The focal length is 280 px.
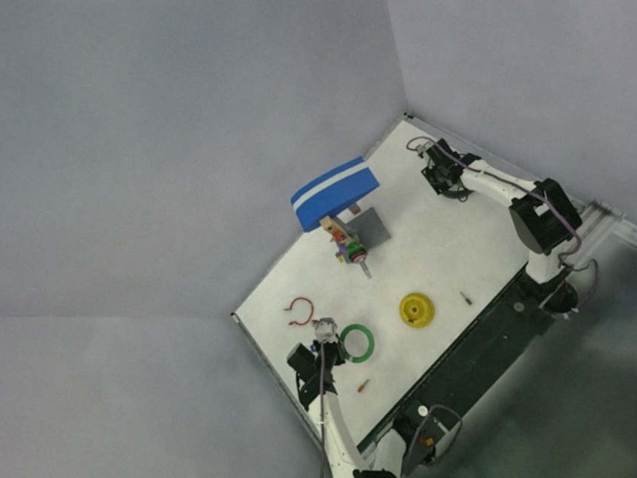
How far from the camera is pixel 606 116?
578mm

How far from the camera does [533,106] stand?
2.305ft

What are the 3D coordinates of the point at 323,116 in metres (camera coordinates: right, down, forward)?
(0.023, -0.405, 0.926)

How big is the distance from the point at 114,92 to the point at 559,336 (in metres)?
1.232

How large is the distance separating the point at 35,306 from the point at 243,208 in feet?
1.817

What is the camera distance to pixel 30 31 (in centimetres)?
46.5

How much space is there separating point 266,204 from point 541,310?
0.943 meters

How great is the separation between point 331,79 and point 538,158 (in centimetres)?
70.9

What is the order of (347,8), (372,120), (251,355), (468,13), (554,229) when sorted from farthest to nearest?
(251,355) → (372,120) → (347,8) → (468,13) → (554,229)

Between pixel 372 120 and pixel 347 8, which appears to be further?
pixel 372 120

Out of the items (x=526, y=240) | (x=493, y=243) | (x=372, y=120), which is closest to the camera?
(x=526, y=240)

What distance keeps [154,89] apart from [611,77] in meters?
0.924

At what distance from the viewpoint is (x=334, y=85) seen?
34.40 inches

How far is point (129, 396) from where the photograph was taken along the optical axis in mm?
740

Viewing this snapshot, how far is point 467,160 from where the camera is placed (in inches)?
26.50

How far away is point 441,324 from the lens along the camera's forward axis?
898 millimetres

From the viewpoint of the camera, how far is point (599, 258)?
751 millimetres

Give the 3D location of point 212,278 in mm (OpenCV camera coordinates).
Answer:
(-387, 146, 1087)

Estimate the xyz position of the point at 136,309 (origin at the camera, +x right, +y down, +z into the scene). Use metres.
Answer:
(-0.572, 0.224, 0.952)

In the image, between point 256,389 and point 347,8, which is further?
point 256,389

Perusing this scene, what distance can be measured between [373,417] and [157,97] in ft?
3.517

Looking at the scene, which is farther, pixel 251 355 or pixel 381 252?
pixel 251 355

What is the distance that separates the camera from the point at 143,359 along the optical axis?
856 mm
